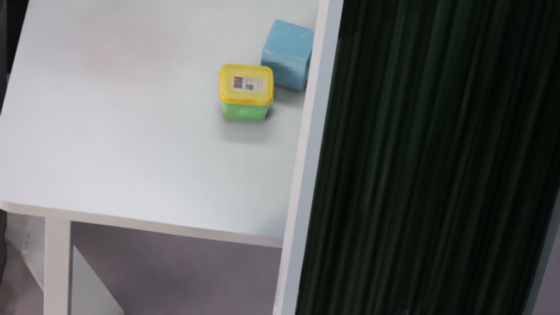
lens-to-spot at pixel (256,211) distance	3.28 meters
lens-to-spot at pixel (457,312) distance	3.40 meters
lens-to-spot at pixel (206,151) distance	3.34 meters
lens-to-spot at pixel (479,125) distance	3.02 meters
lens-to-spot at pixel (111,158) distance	3.32 meters
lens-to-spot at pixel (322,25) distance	2.66 meters
